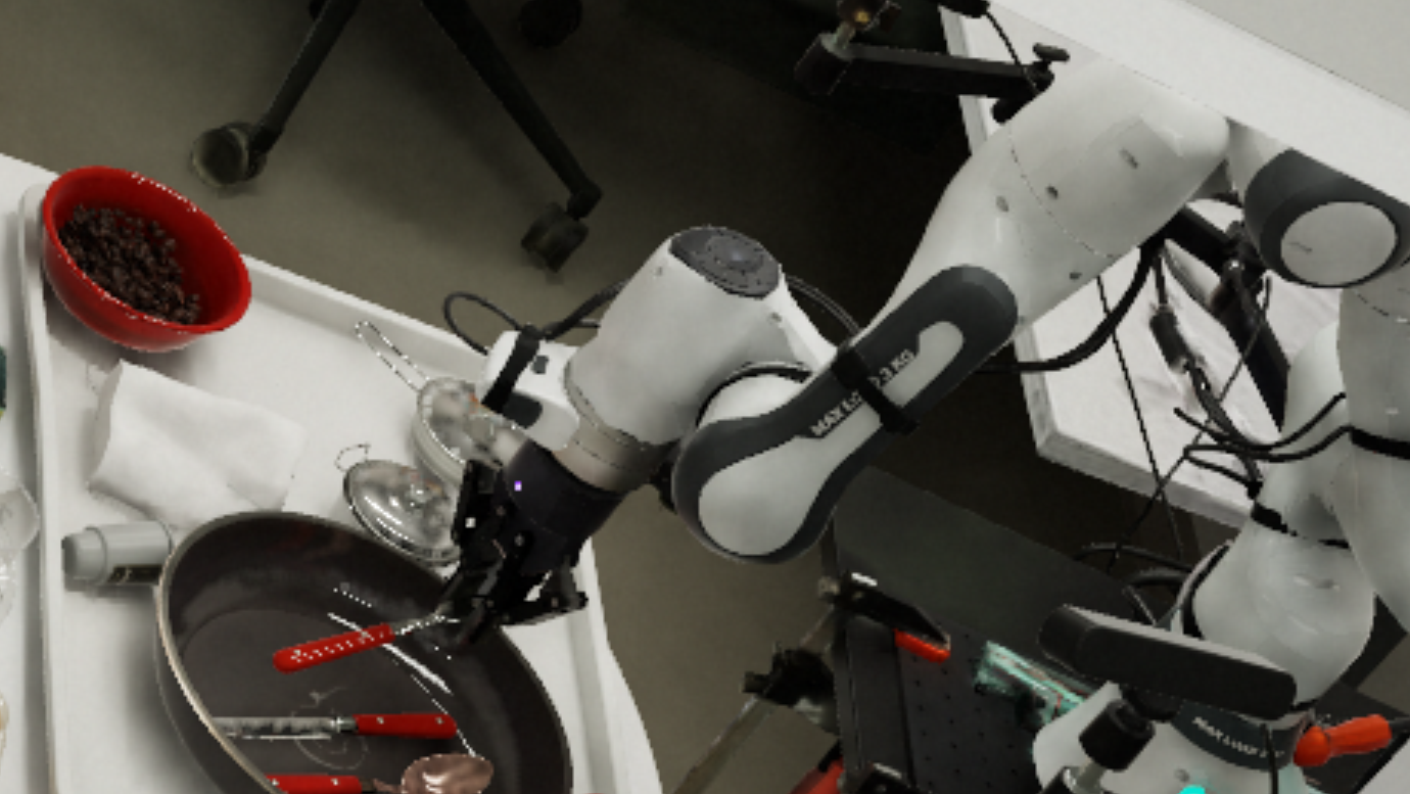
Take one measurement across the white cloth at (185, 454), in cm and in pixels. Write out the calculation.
Real size ≈ 13.7 cm
Endpoints: (95, 425), (288, 489)
Size in pixels = √((288 − 95)² + (489 − 425)²) = 203 px
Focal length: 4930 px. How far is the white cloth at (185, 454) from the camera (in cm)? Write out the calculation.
Depth = focal length × real size ÷ size in pixels = 4930 × 13.7 ÷ 203 = 332.7 cm
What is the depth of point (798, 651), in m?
3.450
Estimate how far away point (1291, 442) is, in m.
3.254
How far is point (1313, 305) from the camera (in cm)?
455.2
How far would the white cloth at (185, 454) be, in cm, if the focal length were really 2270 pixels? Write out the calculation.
Depth = focal length × real size ÷ size in pixels = 2270 × 13.7 ÷ 203 = 153.2 cm
